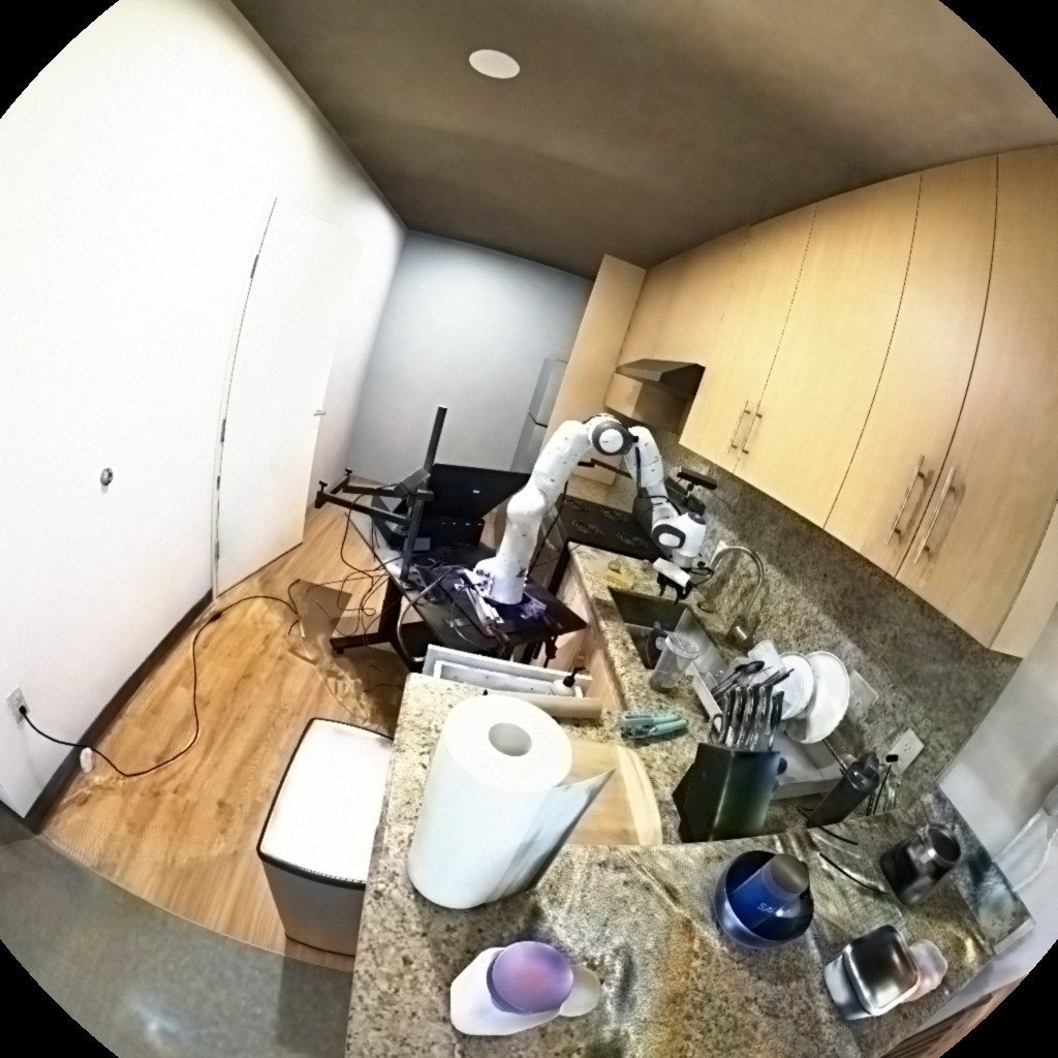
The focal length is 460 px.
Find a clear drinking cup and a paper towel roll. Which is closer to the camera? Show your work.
Clear drinking cup: at (678, 662), depth: about 114.5 cm
Paper towel roll: at (492, 792), depth: about 33.3 cm
Compare the depths: 33.3 < 114.5
Closer: paper towel roll
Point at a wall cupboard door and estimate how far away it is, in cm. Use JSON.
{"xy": [846, 307], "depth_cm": 99.5}
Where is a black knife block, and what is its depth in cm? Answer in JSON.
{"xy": [718, 797], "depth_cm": 68.1}
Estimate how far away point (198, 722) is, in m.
1.401
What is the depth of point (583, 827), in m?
0.686
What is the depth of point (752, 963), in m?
0.388
